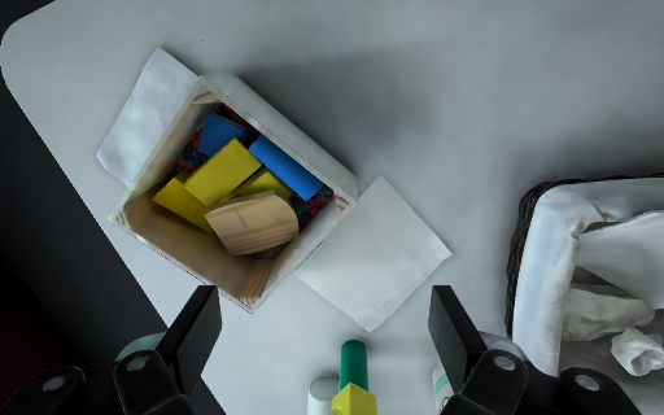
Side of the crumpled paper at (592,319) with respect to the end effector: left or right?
right
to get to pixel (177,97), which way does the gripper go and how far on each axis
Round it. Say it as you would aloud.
left: twelve centimetres, up: seven centimetres and forward: sixteen centimetres
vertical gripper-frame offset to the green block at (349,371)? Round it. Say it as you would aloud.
down: seventeen centimetres
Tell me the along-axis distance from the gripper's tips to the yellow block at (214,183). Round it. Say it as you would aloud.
thirteen centimetres
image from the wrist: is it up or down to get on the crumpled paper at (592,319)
down
